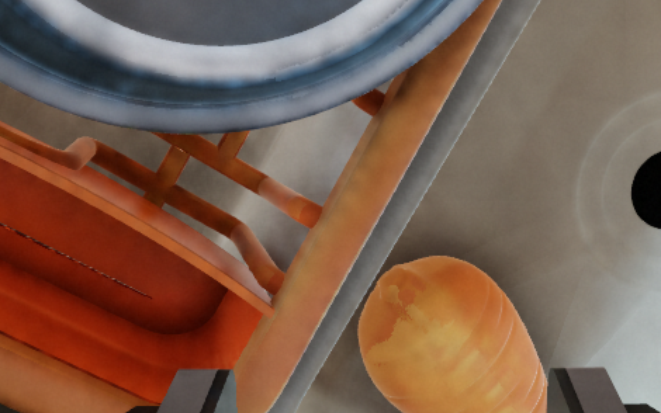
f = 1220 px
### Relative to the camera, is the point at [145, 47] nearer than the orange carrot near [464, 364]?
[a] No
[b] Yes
b

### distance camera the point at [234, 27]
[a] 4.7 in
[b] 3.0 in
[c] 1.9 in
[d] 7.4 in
d

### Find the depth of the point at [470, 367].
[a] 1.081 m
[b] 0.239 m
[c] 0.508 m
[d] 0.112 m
b

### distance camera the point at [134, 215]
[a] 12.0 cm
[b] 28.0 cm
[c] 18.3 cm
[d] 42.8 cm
c

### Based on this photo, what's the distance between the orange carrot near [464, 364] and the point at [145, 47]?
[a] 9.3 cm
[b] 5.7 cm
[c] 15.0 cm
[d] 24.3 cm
a

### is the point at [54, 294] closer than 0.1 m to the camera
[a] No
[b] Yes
a

